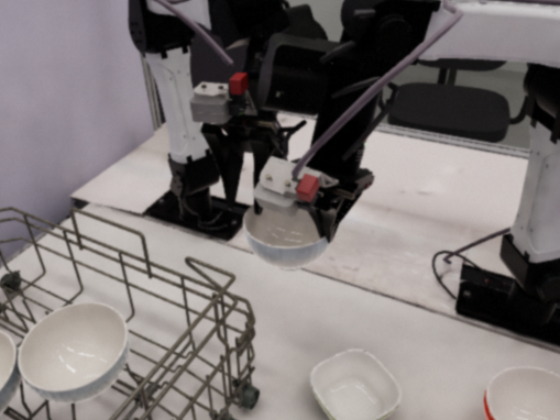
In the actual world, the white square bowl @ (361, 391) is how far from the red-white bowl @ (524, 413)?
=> 0.199m
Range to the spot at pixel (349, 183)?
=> 0.493m
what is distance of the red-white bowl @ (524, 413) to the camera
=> 0.629m
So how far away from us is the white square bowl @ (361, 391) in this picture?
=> 0.676m
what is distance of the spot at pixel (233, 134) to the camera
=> 0.610m
